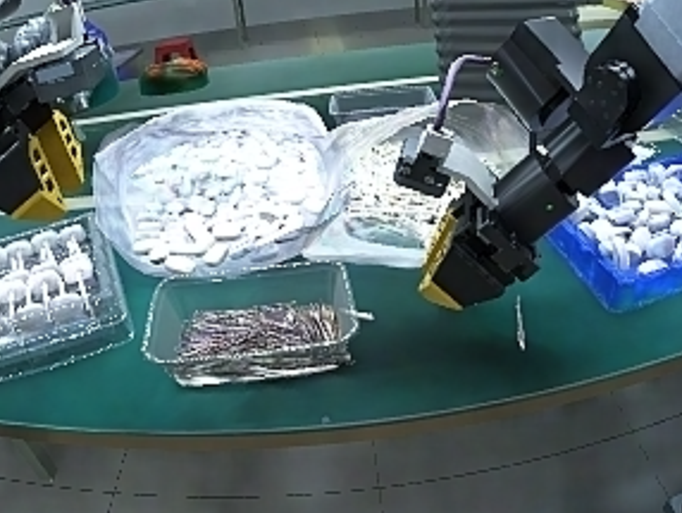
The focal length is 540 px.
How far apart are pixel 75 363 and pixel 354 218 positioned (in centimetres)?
34.0

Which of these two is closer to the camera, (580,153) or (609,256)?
(580,153)

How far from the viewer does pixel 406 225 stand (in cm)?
58.3

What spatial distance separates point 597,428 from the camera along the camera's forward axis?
1.178 metres

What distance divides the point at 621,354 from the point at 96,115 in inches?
45.77

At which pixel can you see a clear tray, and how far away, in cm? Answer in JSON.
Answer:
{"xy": [103, 292], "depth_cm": 46.6}

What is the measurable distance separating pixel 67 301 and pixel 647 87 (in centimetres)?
49.7

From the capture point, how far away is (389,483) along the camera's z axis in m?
1.149

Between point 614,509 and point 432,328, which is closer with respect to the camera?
point 432,328

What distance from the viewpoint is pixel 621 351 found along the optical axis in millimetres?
414

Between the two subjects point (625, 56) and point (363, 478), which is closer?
point (625, 56)

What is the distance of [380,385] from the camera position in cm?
42.6

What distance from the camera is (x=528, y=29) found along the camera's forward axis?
34.6 cm

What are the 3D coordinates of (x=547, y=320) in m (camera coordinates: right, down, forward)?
(0.184, 0.064, 0.462)

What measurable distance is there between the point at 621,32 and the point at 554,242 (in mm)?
320

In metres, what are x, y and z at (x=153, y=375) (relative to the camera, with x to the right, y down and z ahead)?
(-0.161, 0.110, 0.449)

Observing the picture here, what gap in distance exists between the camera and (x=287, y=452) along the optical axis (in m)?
1.244

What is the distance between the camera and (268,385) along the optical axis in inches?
17.15
